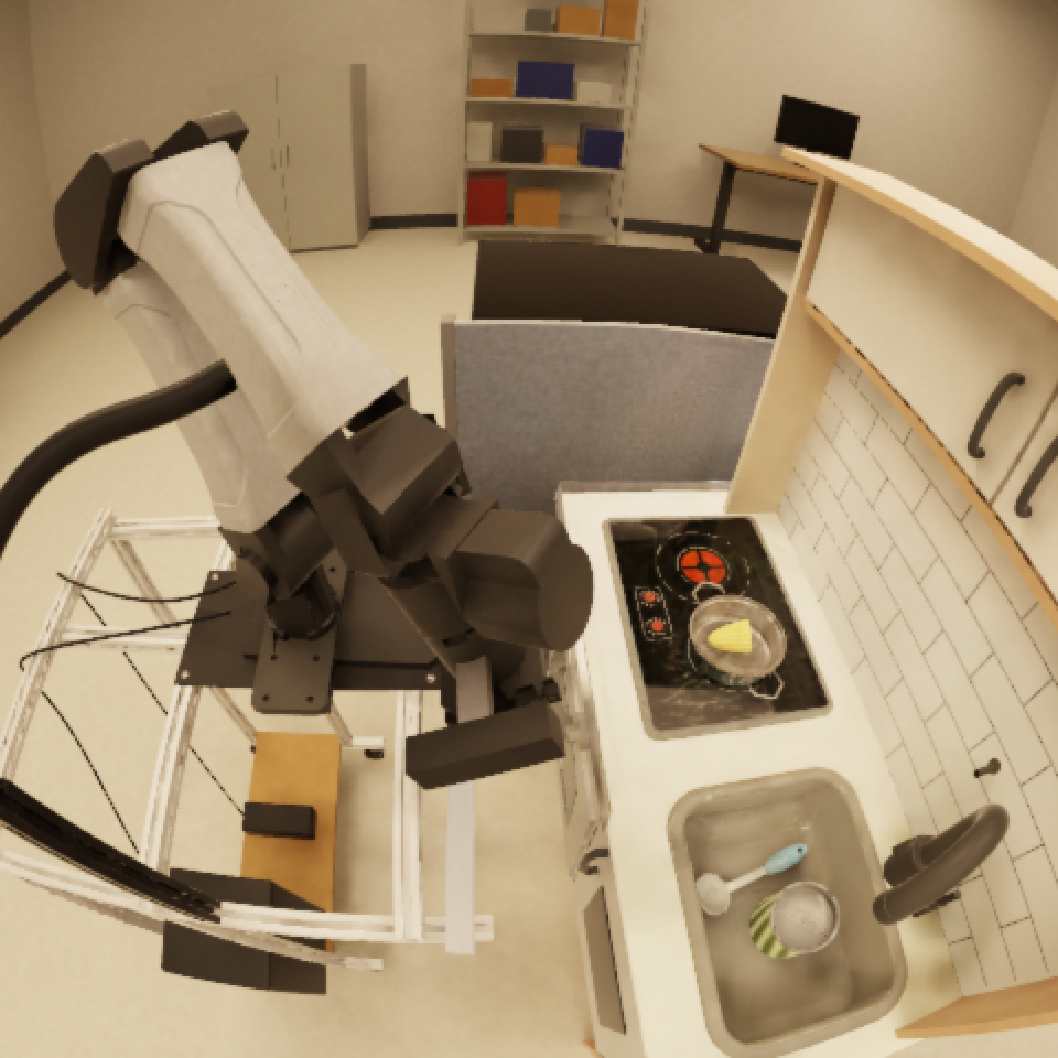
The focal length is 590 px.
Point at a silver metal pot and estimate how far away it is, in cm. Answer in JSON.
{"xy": [774, 651], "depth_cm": 55.4}
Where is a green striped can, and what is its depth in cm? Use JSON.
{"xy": [776, 922], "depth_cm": 39.5}
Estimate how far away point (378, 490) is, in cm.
27.2
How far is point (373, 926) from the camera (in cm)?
35.1
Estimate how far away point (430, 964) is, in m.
0.824
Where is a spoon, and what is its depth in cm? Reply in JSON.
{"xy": [715, 900], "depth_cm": 44.6}
